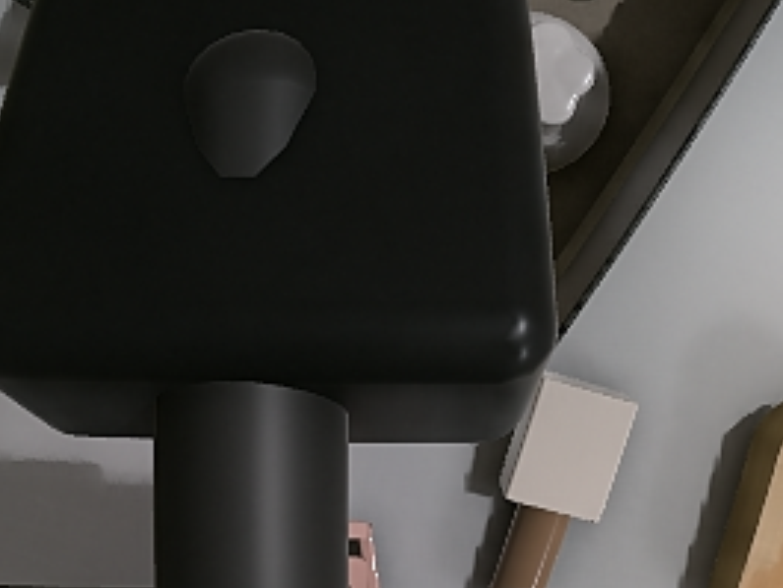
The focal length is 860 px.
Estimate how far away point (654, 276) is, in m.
0.262
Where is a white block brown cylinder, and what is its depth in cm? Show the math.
Position in the image: (586, 438)
Edges: (545, 511), (587, 384)
Apparent size = sqrt((587 - 545)^2 + (511 - 384)^2) = 134 px
Actual size ≈ 3.9 cm
Distance from the camera = focal length * actual size / apparent size = 860 * 3.9 / 134 = 25.0 cm
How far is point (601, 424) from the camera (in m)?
0.245
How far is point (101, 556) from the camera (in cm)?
27.2
